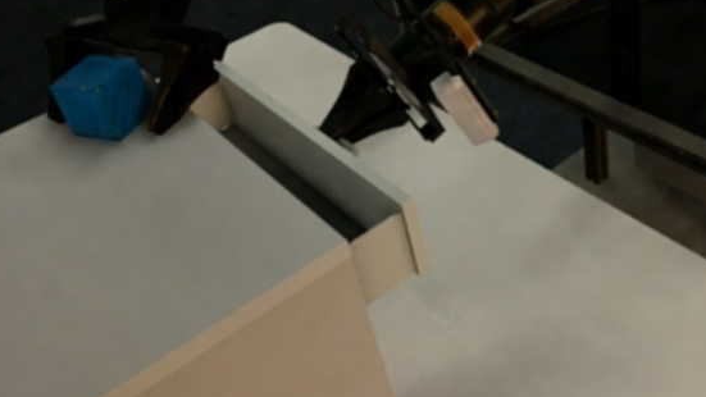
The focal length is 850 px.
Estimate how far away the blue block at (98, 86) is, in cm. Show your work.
Actual size ≈ 7.8 cm
Edges: (84, 58), (124, 138)
Size in the image = √((124 - 84)² + (138 - 58)²) = 89 px
Distance = focal length × actual size / size in the image = 850 × 7.8 / 89 = 74.5 cm
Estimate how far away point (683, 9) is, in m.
1.368
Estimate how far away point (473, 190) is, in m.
1.133
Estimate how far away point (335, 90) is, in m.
1.375
